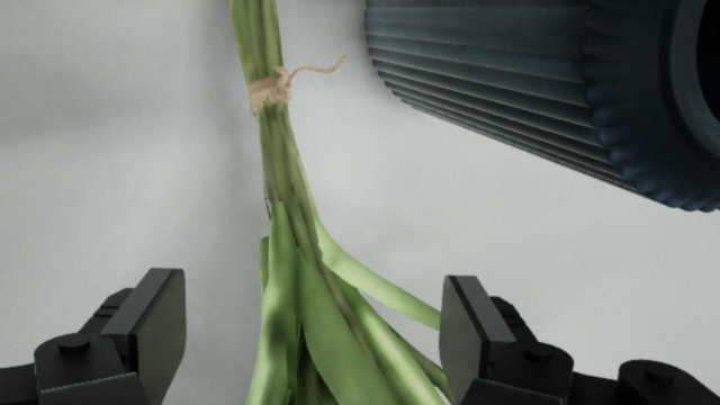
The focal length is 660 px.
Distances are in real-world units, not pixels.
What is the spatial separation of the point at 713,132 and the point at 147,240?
25.2 centimetres

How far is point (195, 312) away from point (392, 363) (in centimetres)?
13.4

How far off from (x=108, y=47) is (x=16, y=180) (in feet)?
0.241

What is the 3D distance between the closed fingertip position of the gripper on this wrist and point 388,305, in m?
0.111

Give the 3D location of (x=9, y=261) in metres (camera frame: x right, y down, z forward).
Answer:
(-0.163, 0.027, 0.307)

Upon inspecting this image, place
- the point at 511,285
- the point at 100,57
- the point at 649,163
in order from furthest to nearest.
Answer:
the point at 511,285
the point at 100,57
the point at 649,163

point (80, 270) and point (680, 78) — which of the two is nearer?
point (680, 78)

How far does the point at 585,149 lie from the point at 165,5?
20.4 cm

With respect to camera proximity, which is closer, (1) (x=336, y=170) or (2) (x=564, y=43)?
(2) (x=564, y=43)

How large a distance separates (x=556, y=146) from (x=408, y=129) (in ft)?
0.507

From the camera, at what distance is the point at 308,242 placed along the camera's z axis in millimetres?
260

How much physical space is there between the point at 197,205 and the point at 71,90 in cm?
7.7

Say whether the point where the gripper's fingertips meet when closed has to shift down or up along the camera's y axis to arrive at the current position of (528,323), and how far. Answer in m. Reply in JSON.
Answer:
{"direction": "down", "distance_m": 0.048}

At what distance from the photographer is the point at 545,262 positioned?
1.287ft

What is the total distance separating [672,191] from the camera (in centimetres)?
17.1

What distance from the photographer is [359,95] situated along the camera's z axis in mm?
332

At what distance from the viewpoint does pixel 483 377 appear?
12.1 centimetres

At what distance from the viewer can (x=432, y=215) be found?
36.2cm

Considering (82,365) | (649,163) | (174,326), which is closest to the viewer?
(82,365)

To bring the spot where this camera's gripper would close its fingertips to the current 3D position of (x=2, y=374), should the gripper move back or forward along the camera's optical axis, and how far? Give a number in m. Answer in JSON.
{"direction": "back", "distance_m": 0.046}

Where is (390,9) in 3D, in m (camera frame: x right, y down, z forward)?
(0.013, -0.083, 0.283)

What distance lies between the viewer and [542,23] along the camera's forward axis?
0.171 m

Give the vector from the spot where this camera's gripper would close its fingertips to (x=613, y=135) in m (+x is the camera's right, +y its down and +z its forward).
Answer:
(0.073, -0.042, 0.008)

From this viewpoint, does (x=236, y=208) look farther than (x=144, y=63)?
Yes

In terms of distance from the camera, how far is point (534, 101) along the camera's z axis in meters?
0.185

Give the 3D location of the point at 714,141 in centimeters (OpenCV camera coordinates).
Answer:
(8.6, -1.5, 15.9)

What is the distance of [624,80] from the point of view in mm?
155
